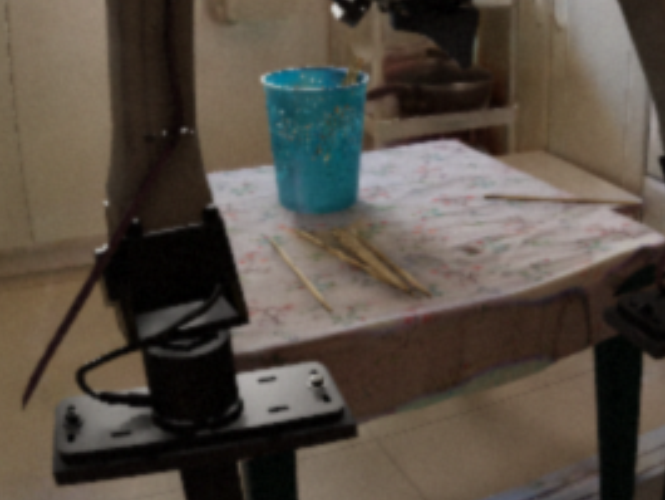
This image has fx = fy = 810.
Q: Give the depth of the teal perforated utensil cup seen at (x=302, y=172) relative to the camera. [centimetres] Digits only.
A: 94.9
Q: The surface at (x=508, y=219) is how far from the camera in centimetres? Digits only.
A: 92.0
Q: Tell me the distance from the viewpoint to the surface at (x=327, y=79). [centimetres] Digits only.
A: 101.4
